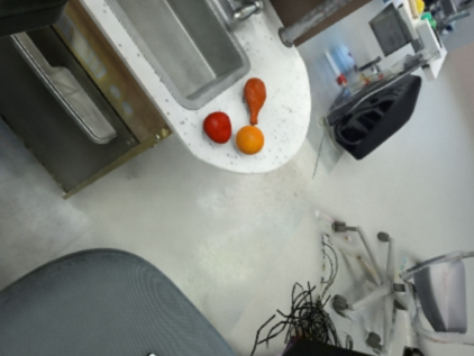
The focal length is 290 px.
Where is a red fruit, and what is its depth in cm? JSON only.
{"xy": [218, 134], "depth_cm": 37.3}
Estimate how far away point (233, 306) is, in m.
1.030
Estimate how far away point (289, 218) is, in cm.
135.0
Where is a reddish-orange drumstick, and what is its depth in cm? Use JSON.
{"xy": [252, 88], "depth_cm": 44.2}
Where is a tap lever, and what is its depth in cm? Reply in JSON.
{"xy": [242, 14], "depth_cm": 44.3}
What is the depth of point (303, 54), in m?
1.831
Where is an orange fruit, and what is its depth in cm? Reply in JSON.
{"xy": [252, 135], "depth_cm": 39.8}
